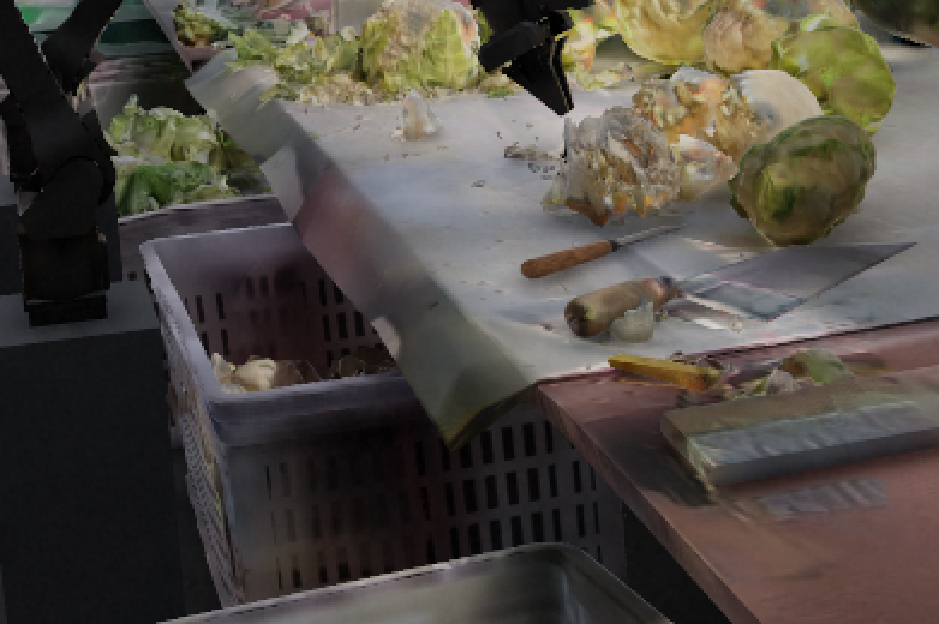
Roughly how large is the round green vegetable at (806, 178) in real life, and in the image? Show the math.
Actual size ≈ 12.8 cm
Opposite edges: (749, 221), (866, 133)
Apparent size = √((866 - 749)² + (221 - 133)²) = 146 px
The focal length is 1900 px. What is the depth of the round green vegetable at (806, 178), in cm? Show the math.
Distance = focal length × actual size / apparent size = 1900 × 12.8 / 146 = 166.6 cm
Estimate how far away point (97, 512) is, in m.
1.494
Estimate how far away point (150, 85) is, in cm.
306.7
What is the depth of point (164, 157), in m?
2.450
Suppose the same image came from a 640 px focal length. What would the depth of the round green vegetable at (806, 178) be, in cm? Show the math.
Distance = focal length × actual size / apparent size = 640 × 12.8 / 146 = 56.1 cm
